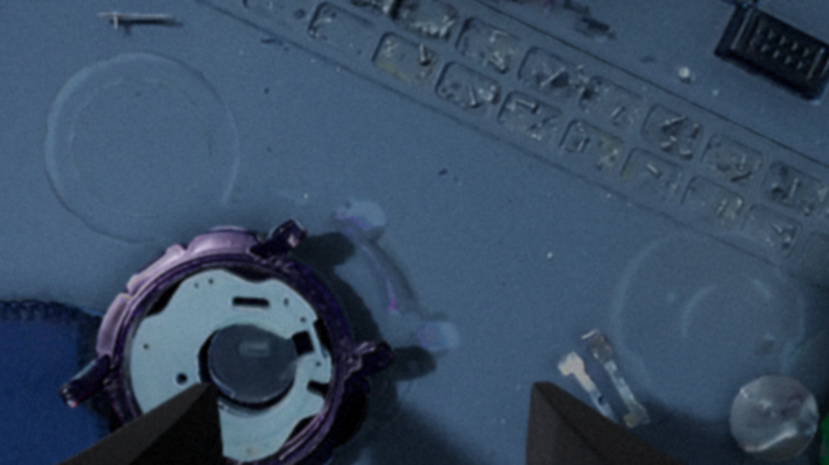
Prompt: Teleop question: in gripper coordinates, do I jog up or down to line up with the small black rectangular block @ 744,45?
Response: Up

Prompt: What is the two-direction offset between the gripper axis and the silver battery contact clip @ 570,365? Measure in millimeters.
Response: Right by 42 mm / down by 25 mm

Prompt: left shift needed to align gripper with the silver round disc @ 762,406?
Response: No

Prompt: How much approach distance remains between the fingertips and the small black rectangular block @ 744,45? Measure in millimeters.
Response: Roughly 77 mm

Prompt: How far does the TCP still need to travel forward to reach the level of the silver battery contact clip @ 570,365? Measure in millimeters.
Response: Roughly 51 mm

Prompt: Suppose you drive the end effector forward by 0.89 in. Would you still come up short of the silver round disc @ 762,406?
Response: Yes

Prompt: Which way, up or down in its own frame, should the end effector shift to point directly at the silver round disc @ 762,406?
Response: Down

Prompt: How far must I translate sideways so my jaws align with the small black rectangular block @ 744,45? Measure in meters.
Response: Right by 0.078 m

